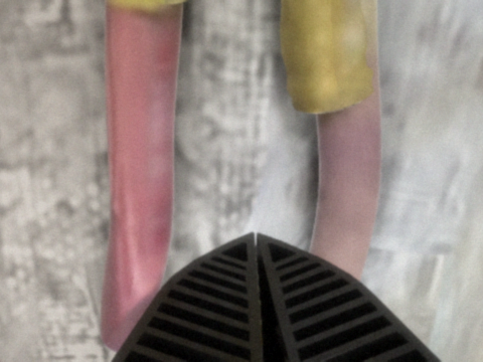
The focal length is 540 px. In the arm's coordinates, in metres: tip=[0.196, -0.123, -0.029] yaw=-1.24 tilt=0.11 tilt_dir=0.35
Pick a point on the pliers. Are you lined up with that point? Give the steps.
Pliers: pixel (127, 265)
Spot straight below the gripper: (239, 210)
Error right in the image ≈ -0.026 m
Error up in the image ≈ -0.006 m
Image right, in the arm's axes = (cos(yaw), sin(yaw)) = (cos(-1.24), sin(-1.24)) = (0.325, -0.946)
Image up, in the arm's axes = (-sin(yaw), cos(yaw)) = (0.946, 0.325)
Move = error right × image right + error up × image up = -0.026 × (0.325, -0.946) + (-0.006) × (0.946, 0.325) = (-0.014, 0.023) m
Target = tip + move = (0.196, -0.123) + (-0.014, 0.023) = (0.182, -0.100) m
Length of the move = √((-0.014)² + 0.023²) = 0.027 m
Lined up (within 0.02 m)? 0.027 ≥ 0.02, so no
